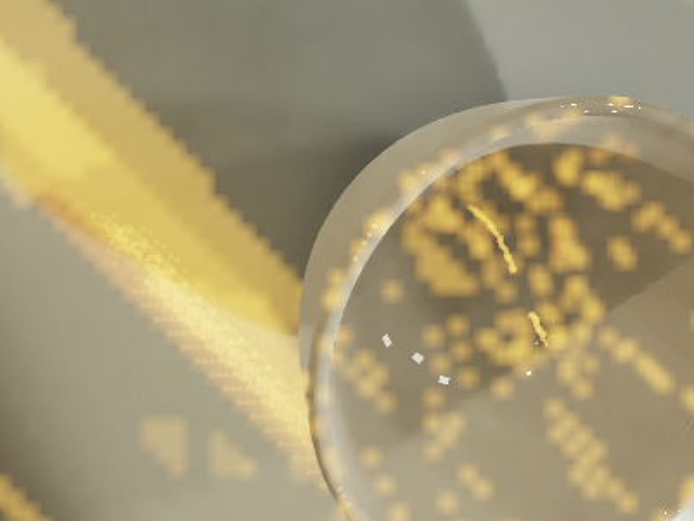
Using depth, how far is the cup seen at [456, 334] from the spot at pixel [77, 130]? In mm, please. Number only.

110

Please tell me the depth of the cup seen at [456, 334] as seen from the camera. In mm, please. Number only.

239

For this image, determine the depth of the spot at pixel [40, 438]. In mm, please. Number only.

221

